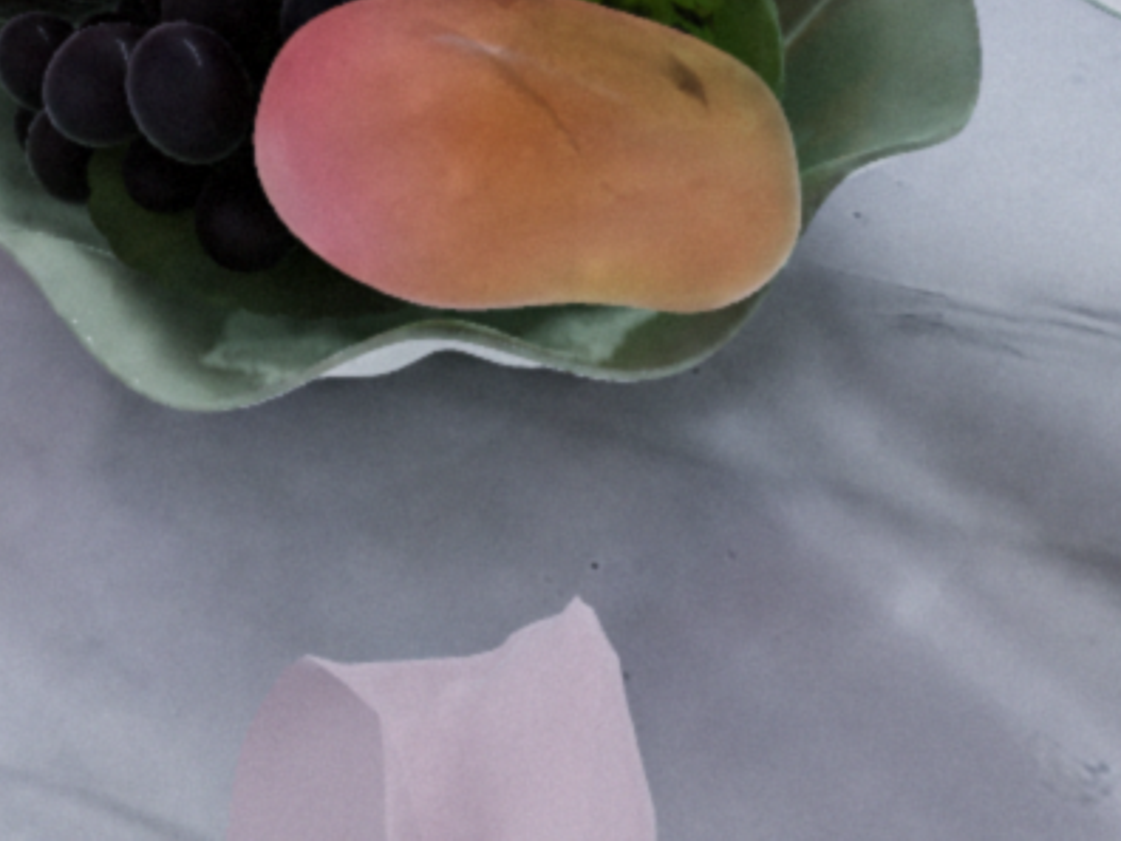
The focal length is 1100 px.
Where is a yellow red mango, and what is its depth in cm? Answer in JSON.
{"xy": [505, 89], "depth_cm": 14.2}
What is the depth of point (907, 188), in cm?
26.3
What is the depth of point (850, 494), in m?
0.22
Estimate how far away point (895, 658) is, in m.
0.20
